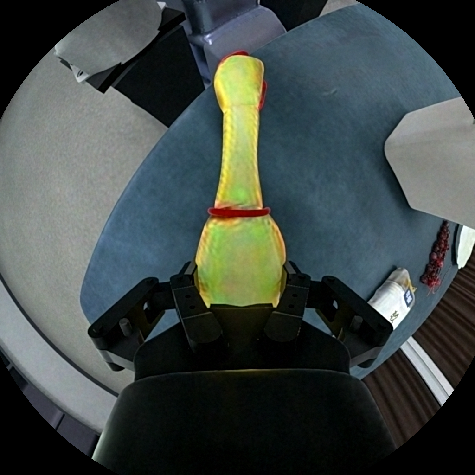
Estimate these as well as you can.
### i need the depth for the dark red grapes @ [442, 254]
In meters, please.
about 0.197 metres

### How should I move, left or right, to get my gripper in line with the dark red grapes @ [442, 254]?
right

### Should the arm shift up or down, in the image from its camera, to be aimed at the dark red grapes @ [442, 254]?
down

